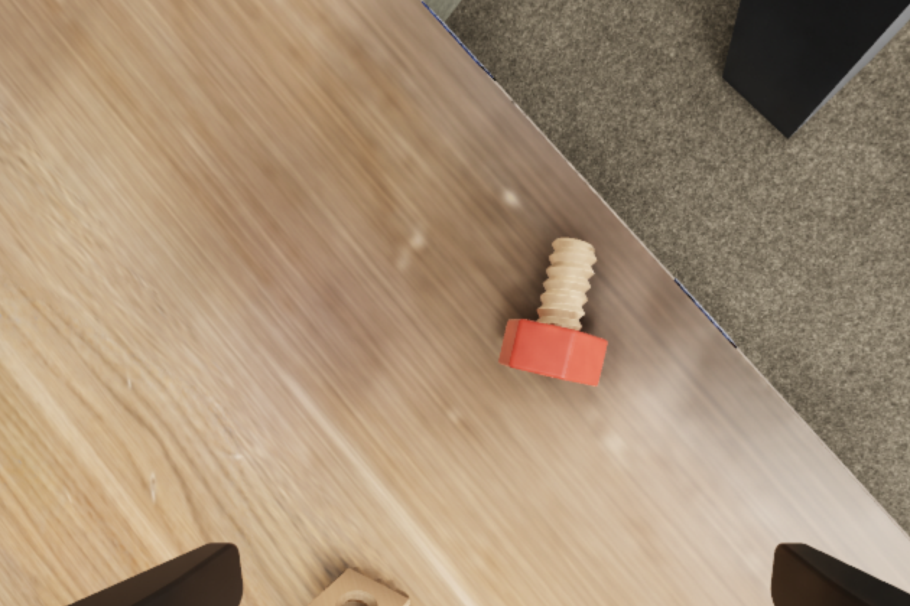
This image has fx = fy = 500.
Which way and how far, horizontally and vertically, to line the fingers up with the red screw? 1.1 centimetres right, 3.3 centimetres up
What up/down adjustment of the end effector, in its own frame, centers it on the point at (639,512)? 2.3 centimetres down
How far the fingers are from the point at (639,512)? about 7.3 centimetres
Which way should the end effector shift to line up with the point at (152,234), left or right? left
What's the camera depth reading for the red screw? about 11.8 centimetres
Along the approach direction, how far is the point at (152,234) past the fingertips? about 11.3 centimetres
